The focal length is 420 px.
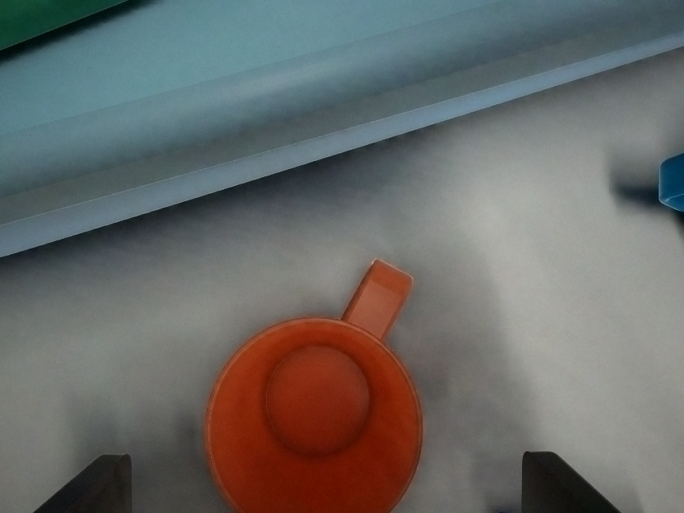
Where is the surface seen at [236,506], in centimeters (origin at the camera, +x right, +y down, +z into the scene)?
(-2.6, 6.2, 10.3)

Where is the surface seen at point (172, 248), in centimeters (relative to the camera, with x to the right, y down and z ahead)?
(-6.1, -0.3, 14.9)

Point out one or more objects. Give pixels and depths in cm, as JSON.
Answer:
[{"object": "orange mug", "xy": [311, 438], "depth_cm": 13.9}]

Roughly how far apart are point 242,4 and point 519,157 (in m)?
0.129

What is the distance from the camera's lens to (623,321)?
0.150 meters

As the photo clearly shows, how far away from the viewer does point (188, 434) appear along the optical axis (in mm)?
141

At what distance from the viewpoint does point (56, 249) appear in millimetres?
147

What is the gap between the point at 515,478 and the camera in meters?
0.142

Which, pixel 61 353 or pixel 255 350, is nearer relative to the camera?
pixel 255 350

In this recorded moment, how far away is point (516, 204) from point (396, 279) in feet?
0.217

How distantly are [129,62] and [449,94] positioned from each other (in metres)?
0.046

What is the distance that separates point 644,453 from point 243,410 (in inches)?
5.33

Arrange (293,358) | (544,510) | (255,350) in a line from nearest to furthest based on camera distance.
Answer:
1. (544,510)
2. (255,350)
3. (293,358)

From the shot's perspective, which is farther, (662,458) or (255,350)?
(662,458)

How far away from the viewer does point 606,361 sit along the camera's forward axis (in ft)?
0.485

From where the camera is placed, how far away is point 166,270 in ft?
0.484

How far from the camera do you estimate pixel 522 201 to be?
15.4 cm

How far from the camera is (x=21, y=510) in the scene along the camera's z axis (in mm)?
137
